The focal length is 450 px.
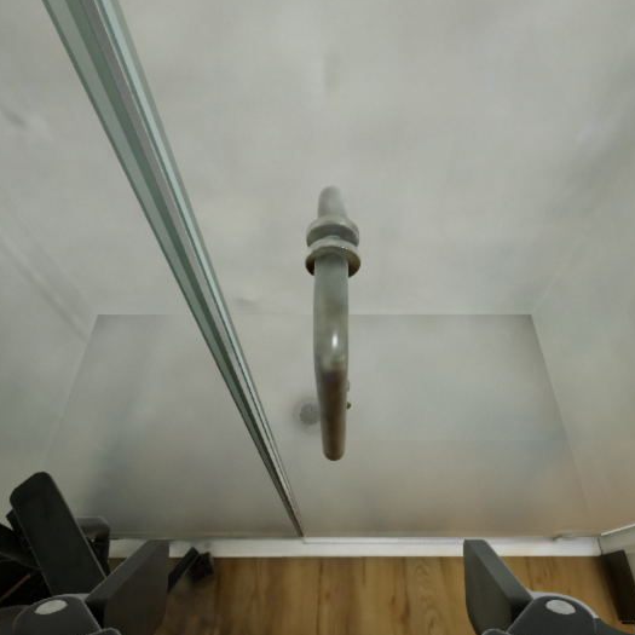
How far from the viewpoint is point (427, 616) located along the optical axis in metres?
1.106

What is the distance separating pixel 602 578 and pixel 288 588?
0.800 m

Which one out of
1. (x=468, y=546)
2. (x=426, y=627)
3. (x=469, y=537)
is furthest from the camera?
(x=469, y=537)

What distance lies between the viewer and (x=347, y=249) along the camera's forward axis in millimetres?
235

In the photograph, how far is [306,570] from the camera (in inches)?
46.15

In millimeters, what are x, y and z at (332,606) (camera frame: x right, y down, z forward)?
(39, 710, 1127)

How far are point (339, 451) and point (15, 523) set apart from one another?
19.98 inches

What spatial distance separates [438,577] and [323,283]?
1.183m

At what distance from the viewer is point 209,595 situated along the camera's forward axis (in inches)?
45.42

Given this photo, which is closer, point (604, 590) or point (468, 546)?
point (468, 546)

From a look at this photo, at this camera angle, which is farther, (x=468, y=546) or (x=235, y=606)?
(x=235, y=606)

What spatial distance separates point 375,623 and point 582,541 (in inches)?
22.88

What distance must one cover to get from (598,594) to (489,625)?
1350 millimetres

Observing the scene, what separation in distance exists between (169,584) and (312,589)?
344mm

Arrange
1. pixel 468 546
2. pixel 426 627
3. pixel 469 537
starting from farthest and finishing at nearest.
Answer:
1. pixel 469 537
2. pixel 426 627
3. pixel 468 546

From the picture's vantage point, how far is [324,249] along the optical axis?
235 mm

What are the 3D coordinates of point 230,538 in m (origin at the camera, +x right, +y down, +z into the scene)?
(-0.221, 0.569, 1.190)

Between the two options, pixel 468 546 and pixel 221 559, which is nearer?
pixel 468 546

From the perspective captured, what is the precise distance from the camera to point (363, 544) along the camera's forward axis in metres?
1.187

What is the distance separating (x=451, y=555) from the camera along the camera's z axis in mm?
1168

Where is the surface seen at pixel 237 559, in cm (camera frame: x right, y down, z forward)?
(-20.3, 62.3, 119.4)

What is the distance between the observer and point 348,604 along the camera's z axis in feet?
3.701

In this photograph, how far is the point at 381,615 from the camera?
111.2 centimetres
